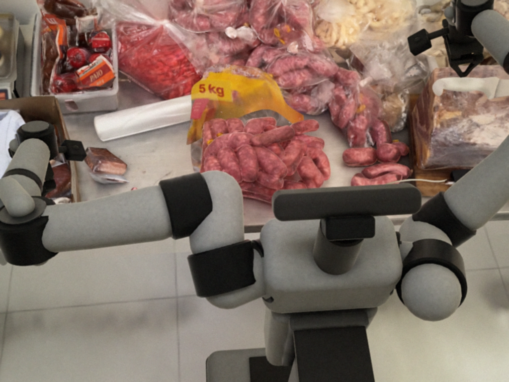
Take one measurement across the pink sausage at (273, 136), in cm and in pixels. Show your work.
True size ≈ 10.8 cm
Edge pixels: (252, 143), (294, 130)
Size in the image = √((294 - 252)² + (143 - 130)²) = 44 px
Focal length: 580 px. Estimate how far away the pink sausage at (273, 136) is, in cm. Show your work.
Depth = focal length · true size / size in the image = 580 · 10.8 / 44 = 142.4 cm
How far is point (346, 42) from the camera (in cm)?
154.2
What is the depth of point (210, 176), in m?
0.82
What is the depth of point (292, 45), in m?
1.48
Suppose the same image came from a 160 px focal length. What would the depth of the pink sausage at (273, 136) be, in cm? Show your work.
Depth = focal length · true size / size in the image = 160 · 10.8 / 44 = 39.3 cm
